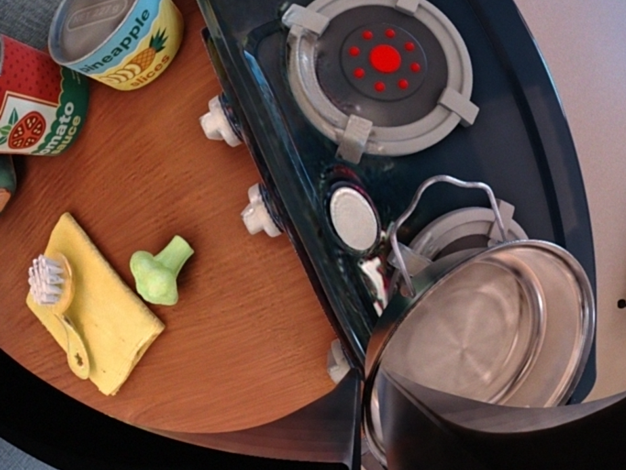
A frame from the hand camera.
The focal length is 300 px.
Is the yellow brush leftwards compared to the claw? Format: JSON
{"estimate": true}
How much do the fingers need to go left or right to get in line with the green toy broccoli (millimetres)? Format: JSON Count right as positive.
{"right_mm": -98}
Moving forward 70 millimeters along where it's aimed, does the hand stay short of the green toy broccoli? Format: JSON
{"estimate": false}
How much approach distance remains between the fingertips and the yellow brush (millimetres)? Format: JSON
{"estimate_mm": 36}
